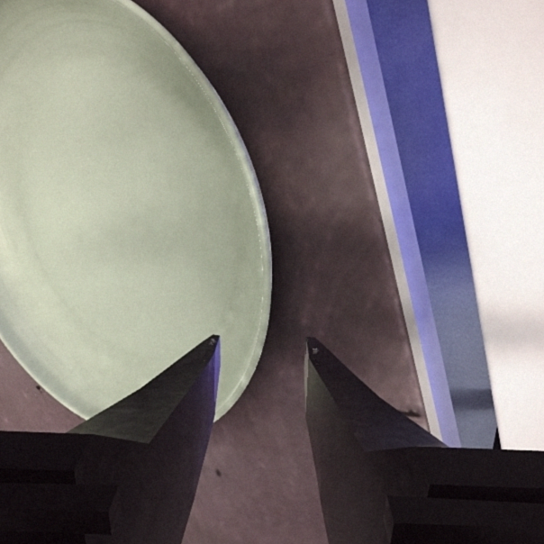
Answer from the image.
[request] Depth estimate for the surface at <112, 127>, please. Say it as you would aloud.
[reply] Twenty-one centimetres
[request] In three-dimensional space, how far apart are the surface at <63, 370> and the surface at <112, 127>? Say it as you would aloud.
[reply] Fourteen centimetres
[request] Which object lies further away from the lens, the surface at <511, 175> or the surface at <63, 370>?
[reply] The surface at <63, 370>
[request] Determine whether the surface at <8, 128> is positioned farther from the camera than the surface at <414, 369>. (yes/no)
[reply] Yes
[request] Work out whether the surface at <428, 270> or the surface at <357, 495> is the more distant one.
[reply] The surface at <428, 270>
